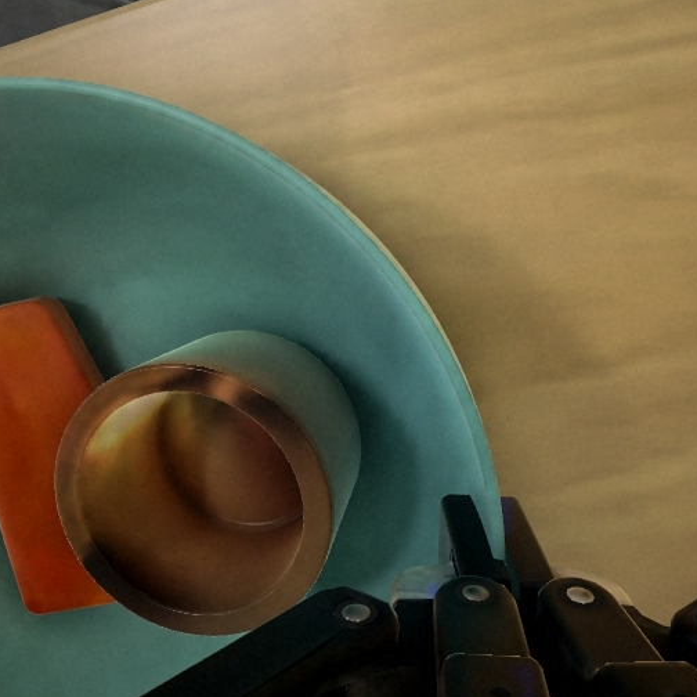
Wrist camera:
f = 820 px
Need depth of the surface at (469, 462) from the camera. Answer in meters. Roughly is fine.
0.16 m
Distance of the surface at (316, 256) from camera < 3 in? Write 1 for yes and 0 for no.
0
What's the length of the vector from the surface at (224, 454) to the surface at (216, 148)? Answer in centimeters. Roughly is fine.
8 cm
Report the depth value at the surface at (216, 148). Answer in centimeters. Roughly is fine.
16 cm
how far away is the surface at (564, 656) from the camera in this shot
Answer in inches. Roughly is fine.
4 in
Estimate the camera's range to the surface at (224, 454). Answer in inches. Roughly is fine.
8 in
